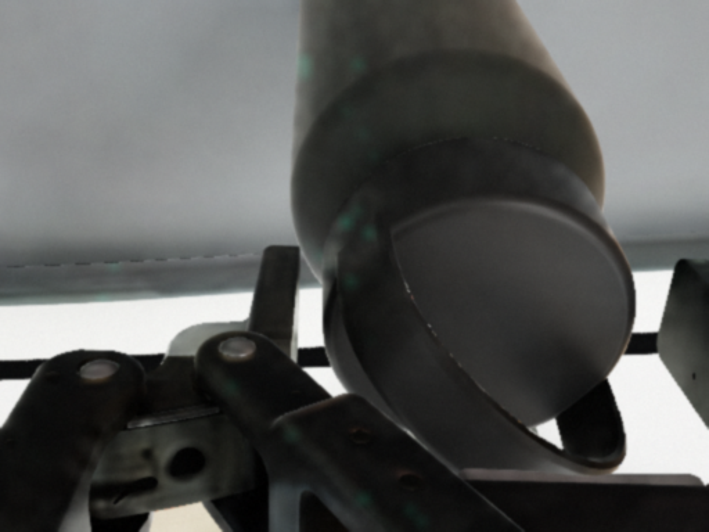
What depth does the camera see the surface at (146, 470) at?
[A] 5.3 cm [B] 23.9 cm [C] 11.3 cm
[C]
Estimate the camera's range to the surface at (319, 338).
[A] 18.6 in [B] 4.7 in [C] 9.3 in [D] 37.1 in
[A]
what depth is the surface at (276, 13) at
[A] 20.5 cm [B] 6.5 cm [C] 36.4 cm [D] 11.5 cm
[C]
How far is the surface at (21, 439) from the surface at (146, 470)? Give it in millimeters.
21 mm
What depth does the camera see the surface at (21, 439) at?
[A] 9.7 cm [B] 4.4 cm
[A]
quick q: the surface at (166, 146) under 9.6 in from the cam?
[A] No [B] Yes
[A]
